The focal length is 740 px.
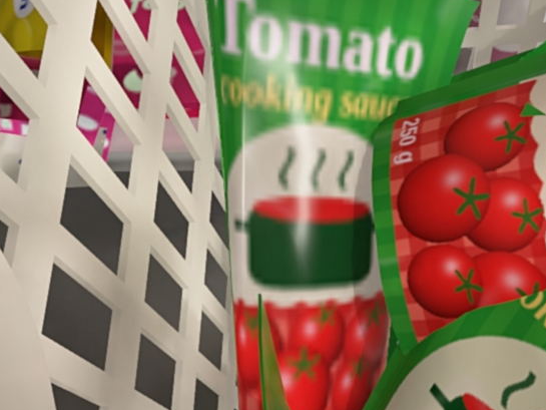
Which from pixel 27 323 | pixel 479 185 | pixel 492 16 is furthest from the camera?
pixel 492 16

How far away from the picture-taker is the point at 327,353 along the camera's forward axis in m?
0.251

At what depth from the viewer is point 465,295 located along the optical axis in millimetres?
220

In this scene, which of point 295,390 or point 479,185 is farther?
point 295,390

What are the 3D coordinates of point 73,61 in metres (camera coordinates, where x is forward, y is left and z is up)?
(0.143, 0.039, 0.028)

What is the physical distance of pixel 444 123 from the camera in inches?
9.31

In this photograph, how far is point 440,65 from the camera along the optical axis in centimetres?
27.1

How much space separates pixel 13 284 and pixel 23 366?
0.013 metres

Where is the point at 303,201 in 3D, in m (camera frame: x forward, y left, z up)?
(0.245, -0.010, 0.001)

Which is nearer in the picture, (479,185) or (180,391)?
(180,391)

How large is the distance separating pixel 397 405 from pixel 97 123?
0.485 m

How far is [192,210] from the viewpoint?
212mm

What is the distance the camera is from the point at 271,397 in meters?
0.141

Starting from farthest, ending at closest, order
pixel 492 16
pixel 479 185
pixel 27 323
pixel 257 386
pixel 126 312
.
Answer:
1. pixel 492 16
2. pixel 257 386
3. pixel 479 185
4. pixel 126 312
5. pixel 27 323

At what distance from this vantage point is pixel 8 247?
0.119 metres

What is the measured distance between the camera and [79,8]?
0.483 feet

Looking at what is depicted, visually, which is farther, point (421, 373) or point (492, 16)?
point (492, 16)

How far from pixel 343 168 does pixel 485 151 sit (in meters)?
0.049

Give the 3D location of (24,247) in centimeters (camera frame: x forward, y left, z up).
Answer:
(12.1, 4.1, -0.7)

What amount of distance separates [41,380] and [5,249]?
0.023 metres

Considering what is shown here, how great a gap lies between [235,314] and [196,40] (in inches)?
17.15

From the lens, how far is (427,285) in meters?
0.226

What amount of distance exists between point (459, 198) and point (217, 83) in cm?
8.0
